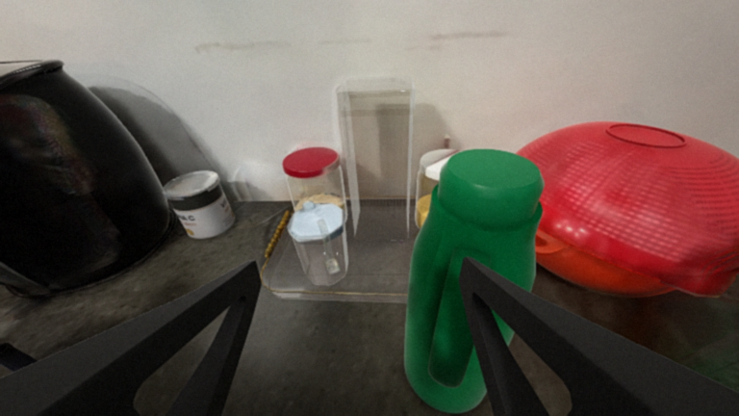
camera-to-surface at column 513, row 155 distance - 17.2 centimeters
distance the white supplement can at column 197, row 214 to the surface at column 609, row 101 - 78.0 centimeters
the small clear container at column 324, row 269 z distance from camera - 38.9 centimeters
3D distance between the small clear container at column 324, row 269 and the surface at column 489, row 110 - 41.1 centimeters
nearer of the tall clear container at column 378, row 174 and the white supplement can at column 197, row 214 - The tall clear container
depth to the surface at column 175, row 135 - 55.7 centimeters
